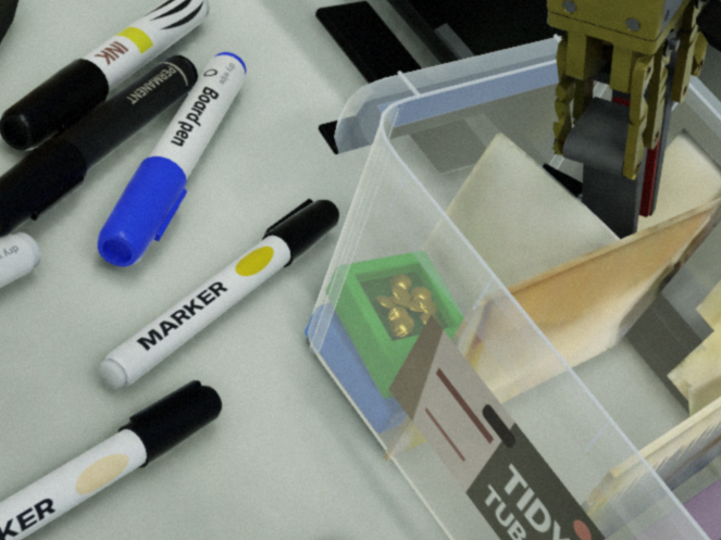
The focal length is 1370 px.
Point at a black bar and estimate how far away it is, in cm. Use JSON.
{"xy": [348, 26], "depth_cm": 69.2}
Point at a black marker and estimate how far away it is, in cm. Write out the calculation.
Position in the image: (177, 73)
Edge pixels: (119, 92), (146, 125)
Span in pixels = √((146 − 119)² + (125 − 92)²) = 43 px
Actual span ≈ 1.8 cm
Depth = focal length × actual span / span in pixels = 1370 × 1.8 / 43 = 57.3 cm
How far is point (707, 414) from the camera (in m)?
0.470
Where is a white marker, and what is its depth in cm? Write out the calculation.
Position in the image: (221, 83)
Edge pixels: (184, 101), (220, 122)
Span in pixels = √((220 − 184)² + (122 − 101)²) = 42 px
Actual span ≈ 1.8 cm
Depth = focal length × actual span / span in pixels = 1370 × 1.8 / 42 = 58.7 cm
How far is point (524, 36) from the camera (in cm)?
67.7
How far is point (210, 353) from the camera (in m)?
0.527
